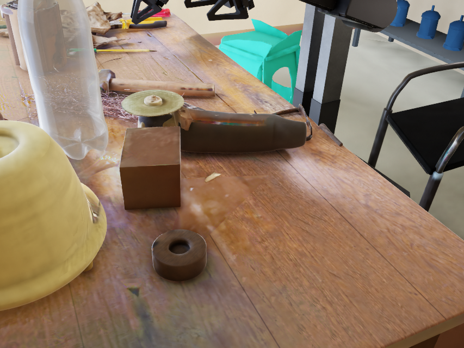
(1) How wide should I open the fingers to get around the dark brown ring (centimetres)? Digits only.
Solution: 6.8
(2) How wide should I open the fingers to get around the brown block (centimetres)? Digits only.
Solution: 8.6
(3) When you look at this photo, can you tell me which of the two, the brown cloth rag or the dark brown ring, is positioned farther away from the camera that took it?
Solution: brown cloth rag
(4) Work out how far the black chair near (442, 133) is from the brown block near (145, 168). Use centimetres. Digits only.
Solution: 135.0
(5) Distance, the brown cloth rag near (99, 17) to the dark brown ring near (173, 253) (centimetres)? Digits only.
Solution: 97.9
